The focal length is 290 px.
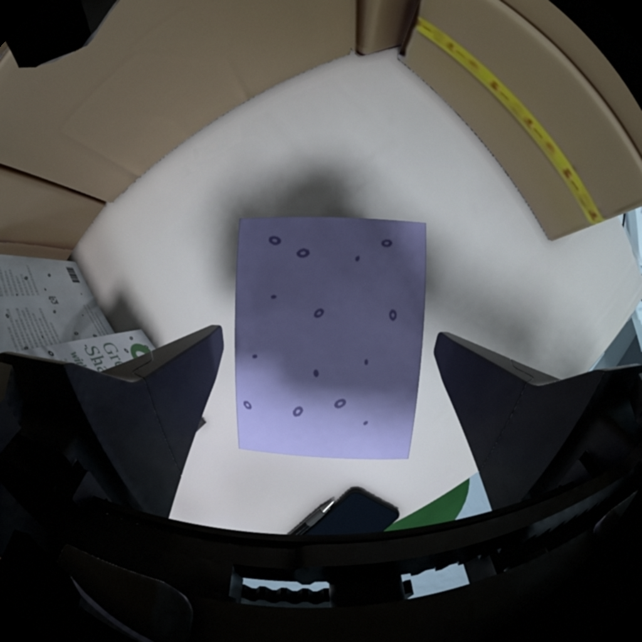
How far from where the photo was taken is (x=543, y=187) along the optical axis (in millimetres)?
207

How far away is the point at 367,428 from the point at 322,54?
36.1cm

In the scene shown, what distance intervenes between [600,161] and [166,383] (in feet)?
1.016

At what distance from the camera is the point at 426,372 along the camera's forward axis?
26.6 cm

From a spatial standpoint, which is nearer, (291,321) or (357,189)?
(291,321)

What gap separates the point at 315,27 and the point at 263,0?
0.234 feet

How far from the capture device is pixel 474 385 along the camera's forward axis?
85 millimetres

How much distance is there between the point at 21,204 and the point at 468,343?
382 mm

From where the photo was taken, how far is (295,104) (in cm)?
25.4

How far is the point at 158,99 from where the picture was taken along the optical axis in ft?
0.609

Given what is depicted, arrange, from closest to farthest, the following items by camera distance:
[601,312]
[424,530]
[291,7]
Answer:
[424,530]
[291,7]
[601,312]

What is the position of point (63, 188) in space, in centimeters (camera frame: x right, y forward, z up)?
(-27.5, 20.0, 14.1)

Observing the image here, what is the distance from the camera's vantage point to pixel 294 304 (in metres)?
0.124

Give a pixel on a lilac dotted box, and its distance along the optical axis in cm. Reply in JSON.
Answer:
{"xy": [323, 354], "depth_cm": 12.5}

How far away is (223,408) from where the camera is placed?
28.3cm

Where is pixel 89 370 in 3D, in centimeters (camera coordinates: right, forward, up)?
(-4.2, 4.1, -0.9)

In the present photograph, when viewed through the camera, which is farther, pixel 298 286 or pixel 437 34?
pixel 437 34

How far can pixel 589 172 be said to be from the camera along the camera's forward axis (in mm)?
147
